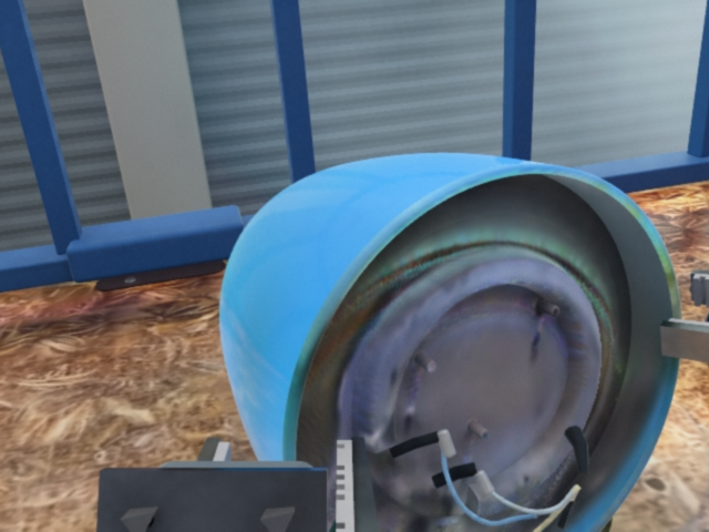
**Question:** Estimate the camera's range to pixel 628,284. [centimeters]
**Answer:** Roughly 25.0 centimeters.

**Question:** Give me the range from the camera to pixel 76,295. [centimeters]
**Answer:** It's about 54.0 centimeters away.

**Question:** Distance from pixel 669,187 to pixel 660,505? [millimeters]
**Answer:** Somewhere around 480 millimeters.

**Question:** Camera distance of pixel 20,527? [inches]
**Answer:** I'd estimate 11.8 inches.

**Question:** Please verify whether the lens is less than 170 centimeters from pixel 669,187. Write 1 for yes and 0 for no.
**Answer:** 1

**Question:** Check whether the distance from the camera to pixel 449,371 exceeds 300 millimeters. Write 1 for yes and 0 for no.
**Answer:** 0

